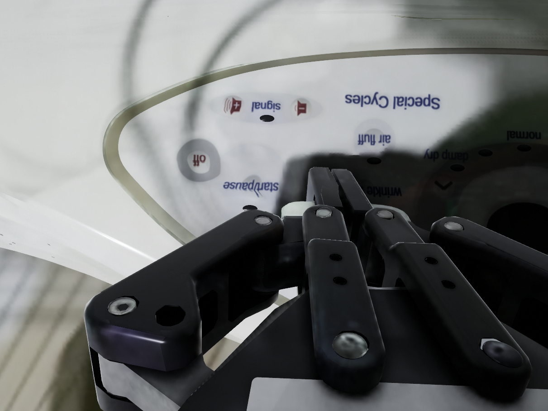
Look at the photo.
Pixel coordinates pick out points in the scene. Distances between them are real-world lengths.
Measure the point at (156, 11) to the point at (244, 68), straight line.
0.046 meters
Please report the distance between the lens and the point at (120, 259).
0.185 meters
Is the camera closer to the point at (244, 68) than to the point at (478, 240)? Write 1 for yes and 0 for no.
0
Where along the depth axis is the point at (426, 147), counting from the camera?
0.189 meters
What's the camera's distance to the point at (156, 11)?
0.189 meters
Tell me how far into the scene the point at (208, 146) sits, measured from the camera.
0.185 meters
